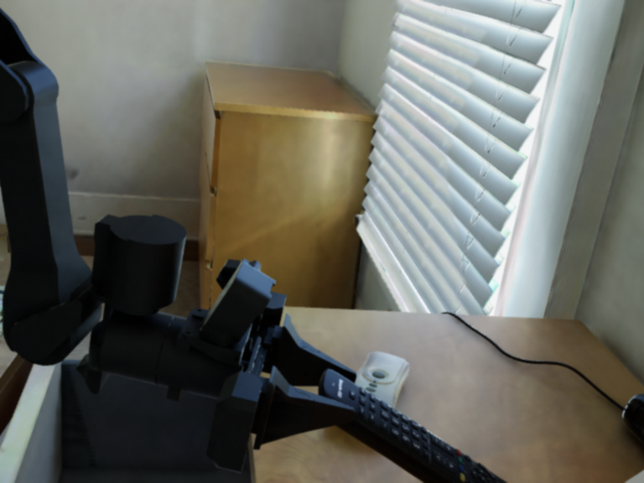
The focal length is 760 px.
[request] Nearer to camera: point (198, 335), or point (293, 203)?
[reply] point (198, 335)
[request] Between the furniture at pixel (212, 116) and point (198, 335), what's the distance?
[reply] 1.74 m
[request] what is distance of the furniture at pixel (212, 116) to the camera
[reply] 2.25 m
